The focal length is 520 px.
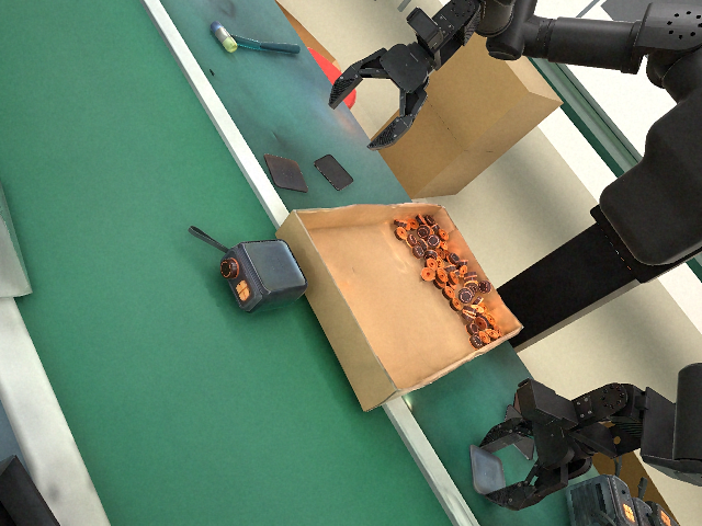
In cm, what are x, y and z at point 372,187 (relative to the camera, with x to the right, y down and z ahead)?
(4.4, -15.5, 108.3)

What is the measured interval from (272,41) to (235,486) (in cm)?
96.4

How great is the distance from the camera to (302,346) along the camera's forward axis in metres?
0.72

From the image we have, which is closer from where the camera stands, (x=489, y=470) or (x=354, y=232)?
(x=489, y=470)

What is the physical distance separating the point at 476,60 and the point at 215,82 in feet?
6.22

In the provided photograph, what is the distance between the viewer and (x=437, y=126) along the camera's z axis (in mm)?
2678

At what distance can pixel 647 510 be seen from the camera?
2.829 ft

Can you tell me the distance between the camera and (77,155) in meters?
0.66

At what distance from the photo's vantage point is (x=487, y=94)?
249.8 centimetres

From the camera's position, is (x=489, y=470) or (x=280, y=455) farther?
(x=489, y=470)

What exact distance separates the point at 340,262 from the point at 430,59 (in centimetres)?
35.0

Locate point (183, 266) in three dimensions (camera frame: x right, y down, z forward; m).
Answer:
(-0.213, 0.005, 0.668)

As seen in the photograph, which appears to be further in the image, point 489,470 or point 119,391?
point 489,470

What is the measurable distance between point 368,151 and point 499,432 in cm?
65.0

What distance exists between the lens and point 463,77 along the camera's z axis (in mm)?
2556

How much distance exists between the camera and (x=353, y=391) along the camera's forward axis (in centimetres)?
73.3

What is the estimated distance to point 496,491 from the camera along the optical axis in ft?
2.47
